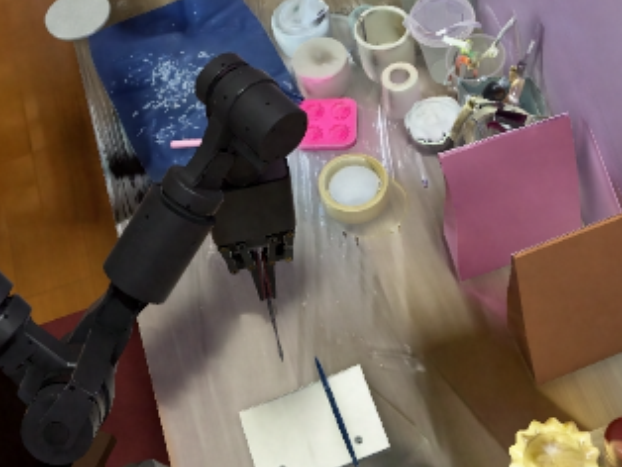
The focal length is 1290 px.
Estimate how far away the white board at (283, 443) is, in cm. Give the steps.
Actual size ≈ 10.2 cm
Edges: (251, 457), (336, 423)
Size in pixels = √((336 − 251)² + (457 − 423)²) = 92 px
Depth = focal length × actual size / size in pixels = 1290 × 10.2 / 92 = 143.0 cm
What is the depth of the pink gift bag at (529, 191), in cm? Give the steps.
Actual size ≈ 17.1 cm
Edges: (443, 219), (578, 176)
Size in pixels = √((578 − 443)² + (219 − 176)²) = 142 px
Depth = focal length × actual size / size in pixels = 1290 × 17.1 / 142 = 155.3 cm
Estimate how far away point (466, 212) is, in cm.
150.1
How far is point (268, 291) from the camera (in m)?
1.508
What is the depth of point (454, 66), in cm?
167.5
